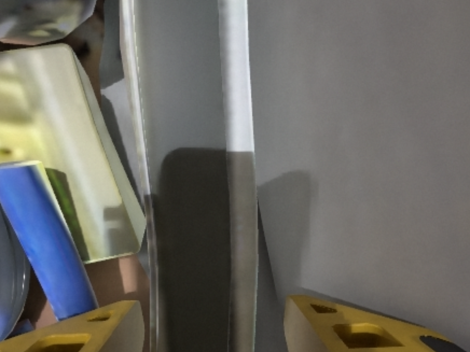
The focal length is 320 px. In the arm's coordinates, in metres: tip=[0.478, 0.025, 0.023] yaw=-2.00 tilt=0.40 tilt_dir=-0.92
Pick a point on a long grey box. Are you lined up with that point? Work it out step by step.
Long grey box: at (174, 34)
Spot straight below the gripper: (197, 274)
Offset right in the image: about -0.009 m
Offset up in the image: about 0.073 m
Image right, in the arm's axes = (cos(yaw), sin(yaw)) = (cos(-2.00), sin(-2.00)) = (-0.416, -0.909)
Image up, in the arm's axes = (-sin(yaw), cos(yaw)) = (0.909, -0.416)
Move = offset right * image right + offset up * image up = -0.009 * (-0.416, -0.909) + 0.073 * (0.909, -0.416) = (0.070, -0.022) m
New position = tip + move = (0.478, 0.025) + (0.070, -0.022) = (0.548, 0.003) m
Distance to move = sqrt(0.070^2 + (-0.022)^2) = 0.073 m
Lined up (within 0.02 m)? 0.073 >= 0.02, so no
